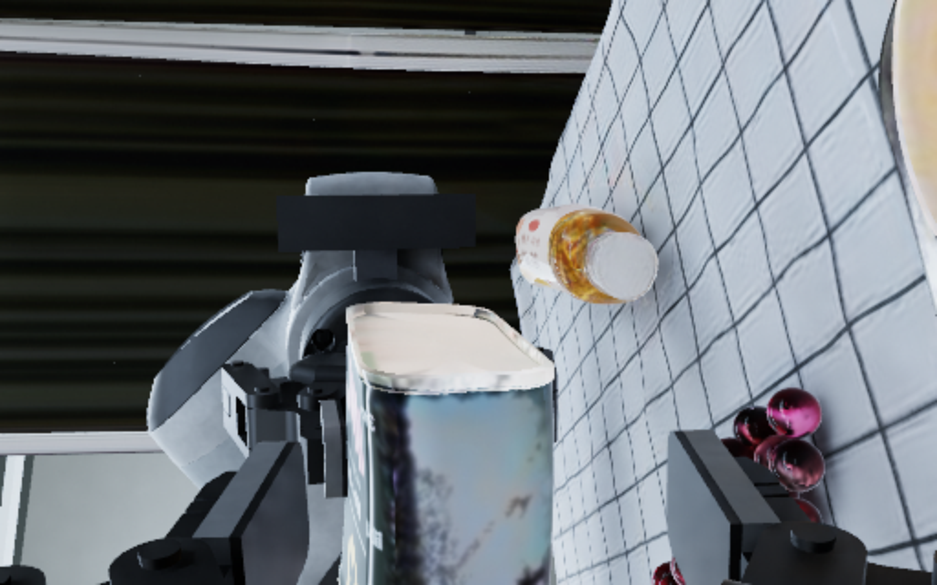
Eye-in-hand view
**Which of the surface at [484, 392] and the drink bottle at pixel [555, 258] is closer to the fingertips of the robot arm?**
surface at [484, 392]

**Self-check: in my camera frame, up or down to aim at the surface at [463, 554]?**
down

**How should I move, left or right, to get my gripper in line with the surface at [778, 278]?**
right

**I need the approach-axis distance from the fingertips to the surface at [778, 278]. Answer in cm.**
22.2

**How much more must the gripper move forward for its fingers to be level with the surface at [463, 554], in cm?**
4.9

